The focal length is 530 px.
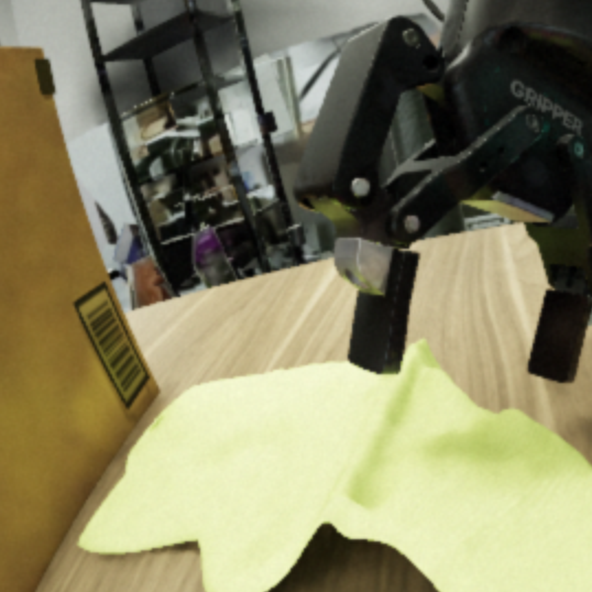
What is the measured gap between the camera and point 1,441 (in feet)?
0.785

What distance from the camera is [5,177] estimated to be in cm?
27.8

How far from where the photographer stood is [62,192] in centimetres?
32.9

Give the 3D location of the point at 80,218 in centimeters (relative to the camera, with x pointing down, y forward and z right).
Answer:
(-5.5, 34.4, -14.9)

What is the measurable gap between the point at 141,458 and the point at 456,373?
18.4cm

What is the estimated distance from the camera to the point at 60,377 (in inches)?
11.66

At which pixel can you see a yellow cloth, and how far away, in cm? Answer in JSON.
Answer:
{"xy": [516, 557], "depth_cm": 10.7}

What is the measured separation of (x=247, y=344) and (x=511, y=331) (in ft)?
0.682

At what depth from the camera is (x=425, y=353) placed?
21.7cm

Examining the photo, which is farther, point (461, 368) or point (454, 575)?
point (461, 368)

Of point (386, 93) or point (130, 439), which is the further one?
point (130, 439)

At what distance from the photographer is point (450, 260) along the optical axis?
452mm

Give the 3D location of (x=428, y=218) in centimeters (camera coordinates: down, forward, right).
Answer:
(-2.2, 14.7, 3.7)

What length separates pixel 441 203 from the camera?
0.148 meters

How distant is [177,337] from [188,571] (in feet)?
1.031

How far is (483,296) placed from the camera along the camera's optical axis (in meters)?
0.359

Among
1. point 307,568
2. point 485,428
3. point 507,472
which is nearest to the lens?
point 507,472

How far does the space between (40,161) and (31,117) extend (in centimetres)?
2.9
